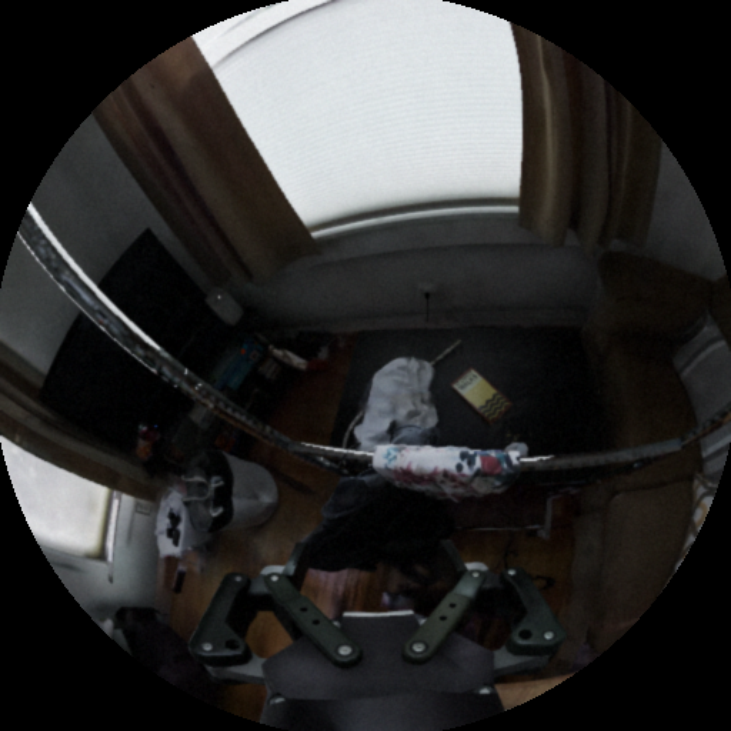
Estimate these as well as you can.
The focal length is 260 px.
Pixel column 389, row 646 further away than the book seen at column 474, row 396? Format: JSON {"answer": false}
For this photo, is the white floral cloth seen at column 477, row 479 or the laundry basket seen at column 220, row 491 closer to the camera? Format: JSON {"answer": "white floral cloth"}
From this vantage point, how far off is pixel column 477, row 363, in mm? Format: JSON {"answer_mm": 822}
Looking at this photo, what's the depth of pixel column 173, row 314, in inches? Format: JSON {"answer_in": 40.5}
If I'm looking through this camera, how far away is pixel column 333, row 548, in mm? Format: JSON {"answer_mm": 435}
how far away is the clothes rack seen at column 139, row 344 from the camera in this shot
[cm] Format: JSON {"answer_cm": 17.3}
